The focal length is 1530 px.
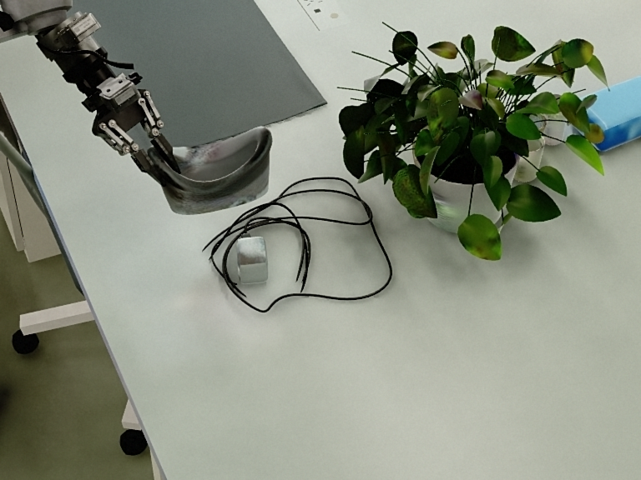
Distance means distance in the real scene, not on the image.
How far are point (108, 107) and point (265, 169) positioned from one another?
0.238 metres

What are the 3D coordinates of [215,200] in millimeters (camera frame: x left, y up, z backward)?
(144, 54, -2106)

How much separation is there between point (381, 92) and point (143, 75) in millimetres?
518

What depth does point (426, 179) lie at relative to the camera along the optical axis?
217.8 cm

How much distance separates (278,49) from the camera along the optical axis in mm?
2706

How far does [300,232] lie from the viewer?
235.2 cm

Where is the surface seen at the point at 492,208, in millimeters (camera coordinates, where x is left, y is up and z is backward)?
(-262, 48, -2328)

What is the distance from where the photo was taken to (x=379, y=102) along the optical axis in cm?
218.0

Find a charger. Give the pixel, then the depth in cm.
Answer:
(250,272), 226.8 cm

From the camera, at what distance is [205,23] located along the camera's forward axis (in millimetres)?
2767

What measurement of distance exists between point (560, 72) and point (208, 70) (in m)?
0.705

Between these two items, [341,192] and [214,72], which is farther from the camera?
[214,72]

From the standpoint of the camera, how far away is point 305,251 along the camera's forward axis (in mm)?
2325

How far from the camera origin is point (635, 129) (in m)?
2.494

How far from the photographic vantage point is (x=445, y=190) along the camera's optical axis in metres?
2.285

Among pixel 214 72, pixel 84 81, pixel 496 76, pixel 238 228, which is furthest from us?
pixel 214 72

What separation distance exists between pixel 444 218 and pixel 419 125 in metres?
0.153

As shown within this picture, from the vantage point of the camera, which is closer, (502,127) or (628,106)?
(502,127)

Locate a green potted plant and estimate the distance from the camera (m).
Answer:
[449,190], 2.281 m
